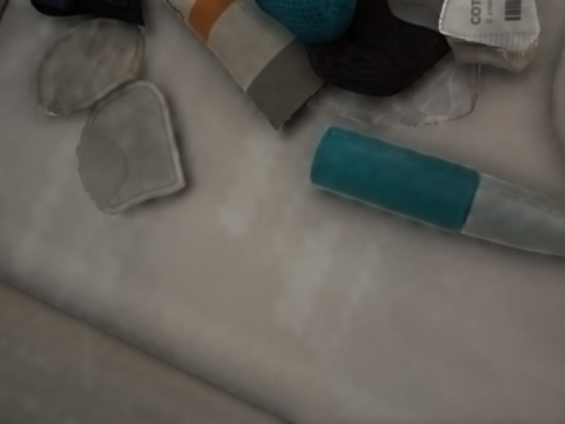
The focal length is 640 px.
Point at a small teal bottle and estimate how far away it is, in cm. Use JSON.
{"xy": [367, 178], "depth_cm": 25.4}
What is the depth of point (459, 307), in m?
0.266
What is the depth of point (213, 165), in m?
0.297
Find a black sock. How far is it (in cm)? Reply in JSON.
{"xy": [378, 45], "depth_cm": 26.1}
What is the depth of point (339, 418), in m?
0.273
